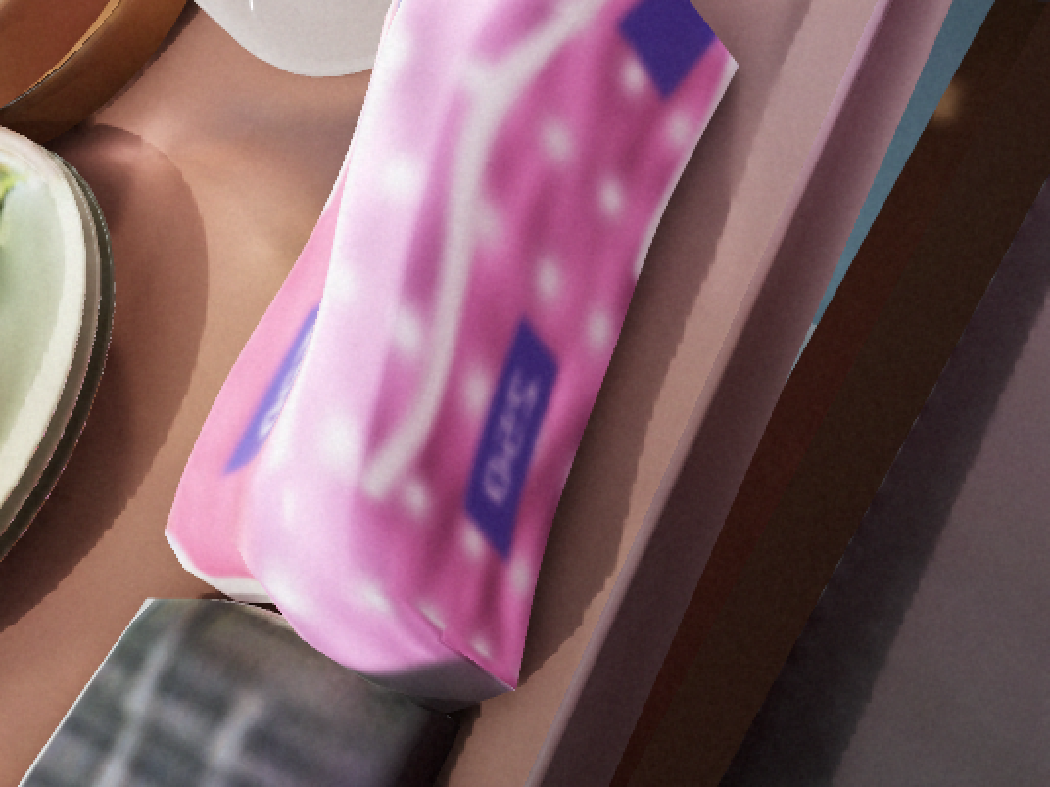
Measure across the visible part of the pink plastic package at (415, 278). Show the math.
Physical size ≈ 9.2 cm
Edge pixels: (309, 238), (612, 353)
Size in the image = √((612 − 309)² + (353 − 238)²) = 324 px
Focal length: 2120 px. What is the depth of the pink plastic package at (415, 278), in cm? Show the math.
Distance from the camera = focal length × physical size ÷ size in the image = 2120 × 9.2 ÷ 324 = 60.2 cm
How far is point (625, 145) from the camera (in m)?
0.593
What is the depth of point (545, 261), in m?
0.566
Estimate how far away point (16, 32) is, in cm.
73.5
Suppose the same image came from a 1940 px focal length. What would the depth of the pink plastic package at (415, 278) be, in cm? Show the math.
Distance from the camera = focal length × physical size ÷ size in the image = 1940 × 9.2 ÷ 324 = 55.1 cm
